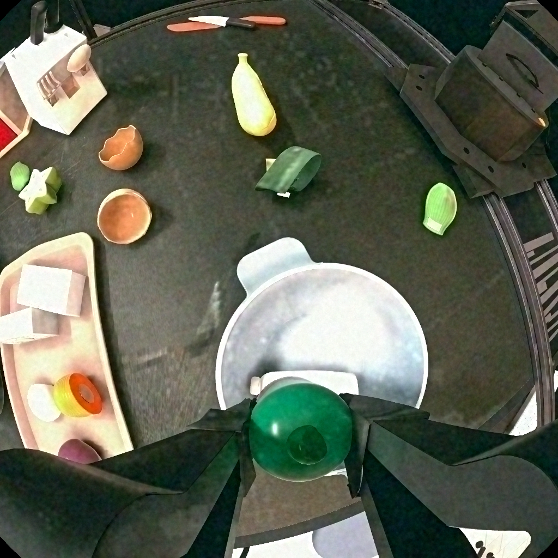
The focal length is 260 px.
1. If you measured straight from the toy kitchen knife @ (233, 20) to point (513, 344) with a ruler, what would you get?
56.1 cm
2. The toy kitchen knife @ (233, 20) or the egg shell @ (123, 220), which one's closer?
the egg shell
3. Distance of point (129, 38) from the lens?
26.1 cm
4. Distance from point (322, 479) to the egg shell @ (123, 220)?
26.7 cm
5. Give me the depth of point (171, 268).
18.9 cm
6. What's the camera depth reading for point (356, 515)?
39.2 cm
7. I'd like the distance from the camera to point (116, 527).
1.2 cm
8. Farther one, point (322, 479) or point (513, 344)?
point (513, 344)
